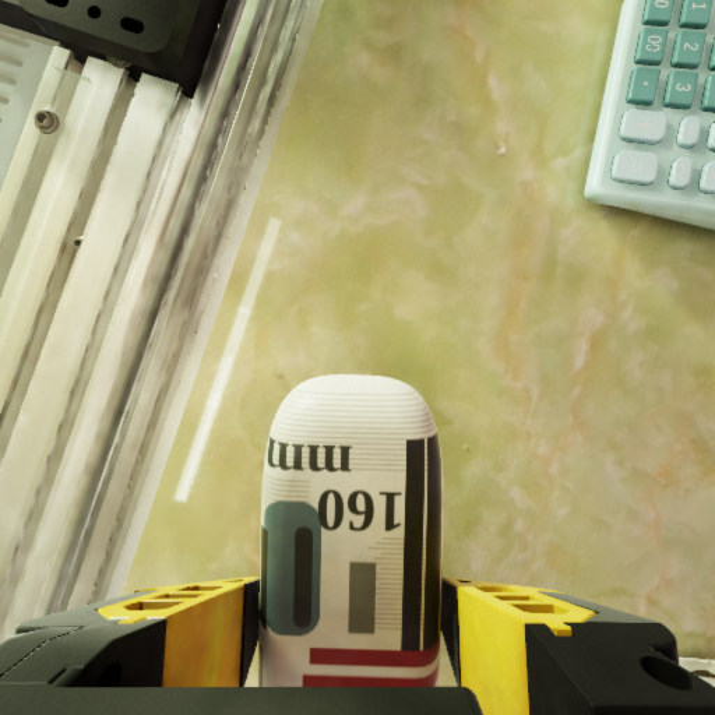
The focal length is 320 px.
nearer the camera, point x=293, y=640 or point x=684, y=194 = point x=293, y=640
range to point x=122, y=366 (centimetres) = 16.7
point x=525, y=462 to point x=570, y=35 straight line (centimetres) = 23.7
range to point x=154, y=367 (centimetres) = 18.3
